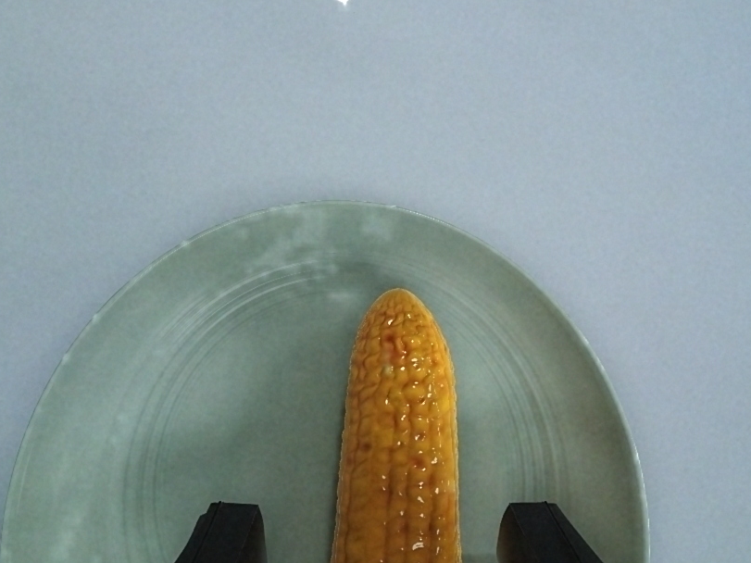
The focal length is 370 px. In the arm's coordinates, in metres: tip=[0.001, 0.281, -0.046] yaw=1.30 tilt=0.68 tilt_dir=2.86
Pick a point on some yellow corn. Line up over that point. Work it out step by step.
Yellow corn: pixel (415, 416)
Spot straight below the gripper: (381, 509)
Gap right in the picture ≈ 0.009 m
Gap up in the picture ≈ 0.031 m
Picture right, in the arm's axes = (cos(yaw), sin(yaw)) = (cos(1.30), sin(1.30)) = (0.267, 0.964)
Picture up, in the arm's axes = (-sin(yaw), cos(yaw)) = (-0.964, 0.267)
Move = gap right × picture right + gap up × picture up = 0.009 × (0.267, 0.964) + 0.031 × (-0.964, 0.267) = (-0.027, 0.017) m
New position = tip + move = (0.001, 0.281) + (-0.027, 0.017) = (-0.026, 0.298) m
Distance to move = √((-0.027)² + 0.017²) = 0.032 m
Lined up before moving (within 0.02 m)? 0.032 ≥ 0.02, so no
